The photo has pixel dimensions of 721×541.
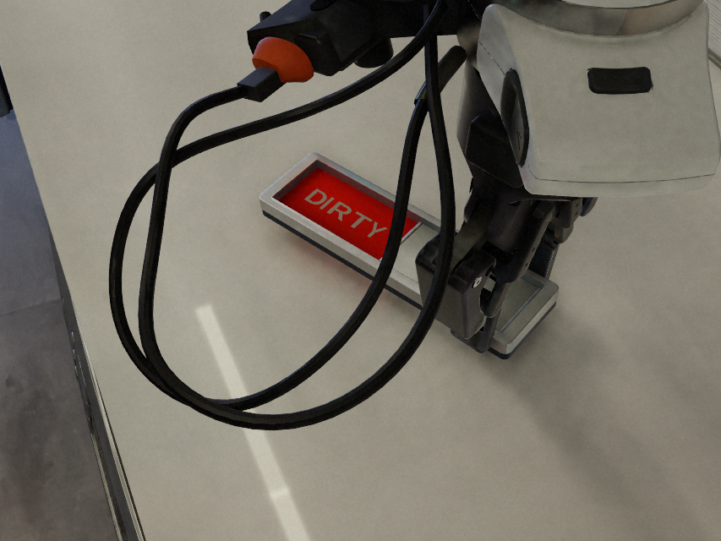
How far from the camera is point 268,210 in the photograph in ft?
1.89

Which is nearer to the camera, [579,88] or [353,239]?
[579,88]

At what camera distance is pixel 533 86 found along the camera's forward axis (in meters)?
0.32

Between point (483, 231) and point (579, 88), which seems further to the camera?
point (483, 231)

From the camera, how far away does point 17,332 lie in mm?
1660

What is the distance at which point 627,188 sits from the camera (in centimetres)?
32.0

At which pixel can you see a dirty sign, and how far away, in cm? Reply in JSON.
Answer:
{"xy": [351, 237], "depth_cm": 55.8}

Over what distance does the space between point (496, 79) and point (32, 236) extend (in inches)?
63.34

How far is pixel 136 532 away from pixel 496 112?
0.29 meters

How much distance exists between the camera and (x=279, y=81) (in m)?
0.38

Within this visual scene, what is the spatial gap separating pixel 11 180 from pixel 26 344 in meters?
0.43

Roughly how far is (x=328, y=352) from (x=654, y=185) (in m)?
0.12

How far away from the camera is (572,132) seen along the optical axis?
1.034 ft

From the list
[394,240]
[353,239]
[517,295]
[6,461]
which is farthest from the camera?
[6,461]

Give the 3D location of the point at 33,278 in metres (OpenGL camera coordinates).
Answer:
(-0.577, -0.014, -1.745)

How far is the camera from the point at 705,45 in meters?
0.33

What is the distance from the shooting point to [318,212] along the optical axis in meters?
0.57

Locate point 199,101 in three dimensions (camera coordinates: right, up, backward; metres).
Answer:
(-0.059, 0.062, -0.364)
